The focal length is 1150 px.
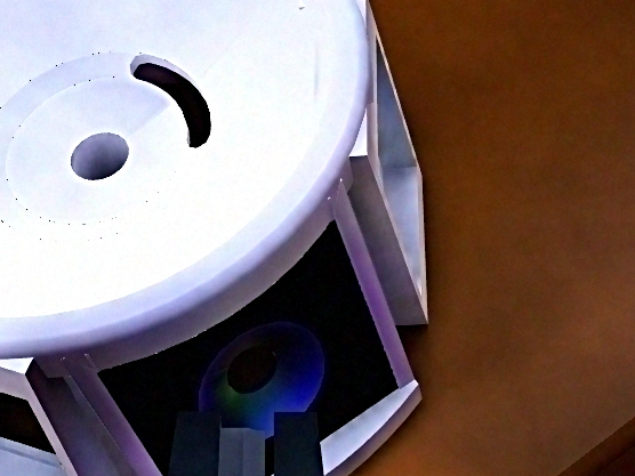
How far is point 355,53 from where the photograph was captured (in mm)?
177

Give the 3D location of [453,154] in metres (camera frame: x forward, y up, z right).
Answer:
(0.229, 0.016, 0.027)

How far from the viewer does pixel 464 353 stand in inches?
8.04

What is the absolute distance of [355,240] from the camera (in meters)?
0.174

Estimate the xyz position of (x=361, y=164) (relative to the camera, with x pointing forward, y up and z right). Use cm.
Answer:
(17.0, 1.1, 0.6)

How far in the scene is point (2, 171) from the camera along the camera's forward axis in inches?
7.67

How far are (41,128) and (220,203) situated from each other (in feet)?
0.146

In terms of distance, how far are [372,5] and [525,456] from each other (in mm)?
111

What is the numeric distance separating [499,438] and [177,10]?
0.093 meters

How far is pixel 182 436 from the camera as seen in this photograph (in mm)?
106

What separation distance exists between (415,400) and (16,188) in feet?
0.252

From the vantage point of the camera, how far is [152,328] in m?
0.156

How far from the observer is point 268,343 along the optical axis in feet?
0.588

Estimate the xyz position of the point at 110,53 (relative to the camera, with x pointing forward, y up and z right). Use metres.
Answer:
(0.205, 0.033, -0.037)

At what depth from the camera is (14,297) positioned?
0.166 metres

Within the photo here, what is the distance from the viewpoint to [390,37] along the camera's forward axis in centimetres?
25.0
